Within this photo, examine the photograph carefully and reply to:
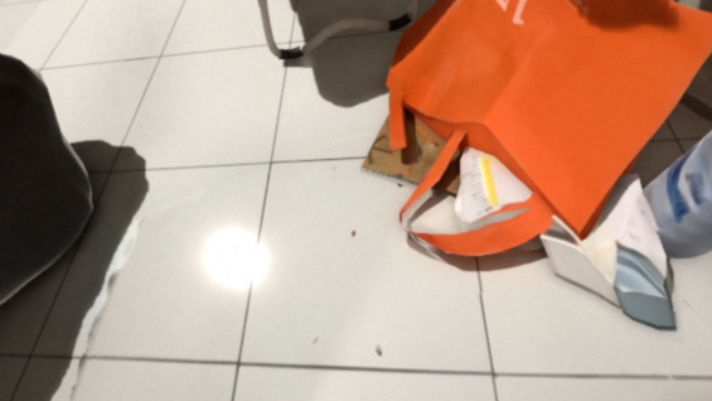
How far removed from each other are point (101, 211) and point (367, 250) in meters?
0.46

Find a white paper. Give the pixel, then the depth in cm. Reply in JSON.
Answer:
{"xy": [479, 193], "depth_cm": 45.9}

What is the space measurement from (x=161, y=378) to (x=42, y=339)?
0.663 feet

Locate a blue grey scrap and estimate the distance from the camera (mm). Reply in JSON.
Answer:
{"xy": [638, 302], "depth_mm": 386}

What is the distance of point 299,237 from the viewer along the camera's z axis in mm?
504

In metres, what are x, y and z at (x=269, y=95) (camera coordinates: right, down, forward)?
(-0.166, -0.200, 0.655)

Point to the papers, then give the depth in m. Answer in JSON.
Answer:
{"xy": [568, 261], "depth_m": 0.413}

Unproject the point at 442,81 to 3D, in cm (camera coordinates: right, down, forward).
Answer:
(13.1, -18.0, 52.0)

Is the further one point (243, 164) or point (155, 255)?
point (243, 164)

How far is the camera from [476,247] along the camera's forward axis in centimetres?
43.1

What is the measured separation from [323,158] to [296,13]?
41.1cm

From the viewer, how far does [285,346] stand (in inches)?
17.10

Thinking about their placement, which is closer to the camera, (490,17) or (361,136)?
(490,17)

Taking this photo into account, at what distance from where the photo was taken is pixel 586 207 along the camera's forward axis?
0.40 meters

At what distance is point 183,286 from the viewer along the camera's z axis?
19.35 inches

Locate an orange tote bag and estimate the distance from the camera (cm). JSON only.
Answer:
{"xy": [557, 72], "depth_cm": 43.5}

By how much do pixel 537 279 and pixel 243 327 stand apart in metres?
0.38

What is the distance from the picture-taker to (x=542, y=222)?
1.386ft

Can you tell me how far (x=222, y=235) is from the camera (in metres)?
0.52

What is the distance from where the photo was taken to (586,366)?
0.38 meters

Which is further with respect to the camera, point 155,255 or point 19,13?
point 19,13
